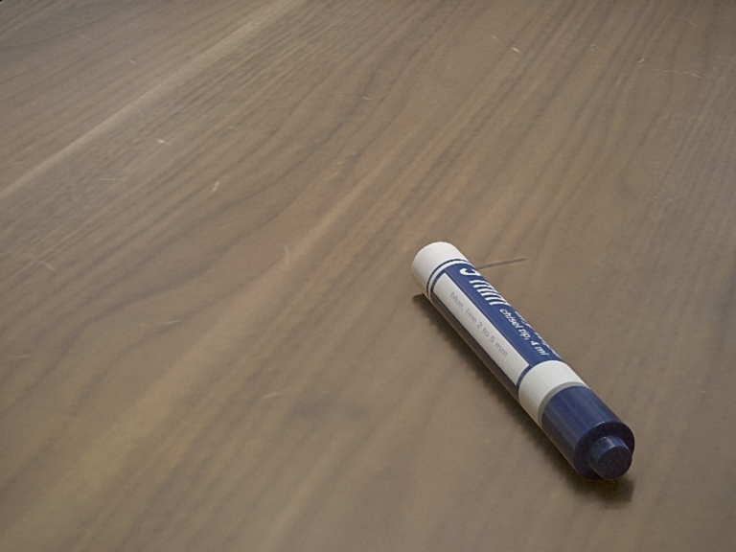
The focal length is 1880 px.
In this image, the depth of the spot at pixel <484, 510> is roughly 47 cm.
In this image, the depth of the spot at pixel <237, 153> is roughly 68 cm.
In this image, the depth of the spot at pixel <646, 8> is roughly 87 cm.
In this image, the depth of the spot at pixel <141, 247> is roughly 60 cm.
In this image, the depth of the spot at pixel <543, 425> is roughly 50 cm.
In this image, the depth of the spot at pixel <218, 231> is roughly 62 cm.
